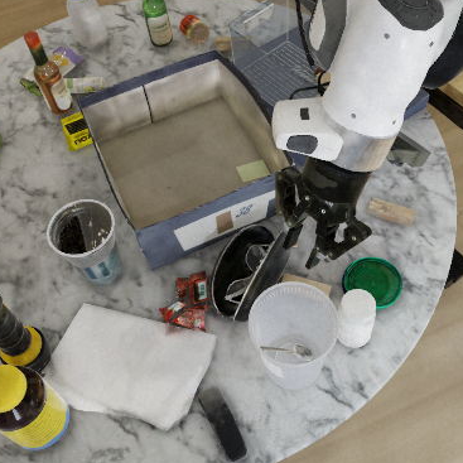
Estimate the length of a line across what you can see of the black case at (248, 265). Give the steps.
Actual size ≈ 16.1 cm
Edges: (222, 315), (269, 229)
Size in the image = √((269 − 222)² + (315 − 229)²) = 98 px
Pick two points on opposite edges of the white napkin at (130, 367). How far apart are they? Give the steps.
Actual size ≈ 22.7 cm
Edges: (54, 349), (197, 384)
Size in the image = √((197 − 54)² + (384 − 349)²) = 147 px
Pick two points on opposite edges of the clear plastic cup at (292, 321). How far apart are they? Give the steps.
Actual size ≈ 14.2 cm
Edges: (275, 285), (318, 375)
Size in the image = √((318 − 275)² + (375 − 285)²) = 100 px
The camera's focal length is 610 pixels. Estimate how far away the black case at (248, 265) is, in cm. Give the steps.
Depth = focal length × actual size ÷ size in the image = 610 × 16.1 ÷ 98 = 100.2 cm
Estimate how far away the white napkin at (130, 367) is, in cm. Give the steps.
Depth = focal length × actual size ÷ size in the image = 610 × 22.7 ÷ 147 = 94.2 cm
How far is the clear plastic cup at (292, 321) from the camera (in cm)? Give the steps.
Depth = focal length × actual size ÷ size in the image = 610 × 14.2 ÷ 100 = 86.6 cm
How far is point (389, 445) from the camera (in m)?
1.536
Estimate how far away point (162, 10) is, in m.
1.229
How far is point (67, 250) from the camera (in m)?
0.910
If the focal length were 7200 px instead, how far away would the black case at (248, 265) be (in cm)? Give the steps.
Depth = focal length × actual size ÷ size in the image = 7200 × 16.1 ÷ 98 = 1182.9 cm
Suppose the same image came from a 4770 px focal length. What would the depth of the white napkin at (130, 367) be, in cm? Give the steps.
Depth = focal length × actual size ÷ size in the image = 4770 × 22.7 ÷ 147 = 736.6 cm
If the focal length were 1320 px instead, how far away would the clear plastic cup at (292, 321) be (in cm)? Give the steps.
Depth = focal length × actual size ÷ size in the image = 1320 × 14.2 ÷ 100 = 187.4 cm
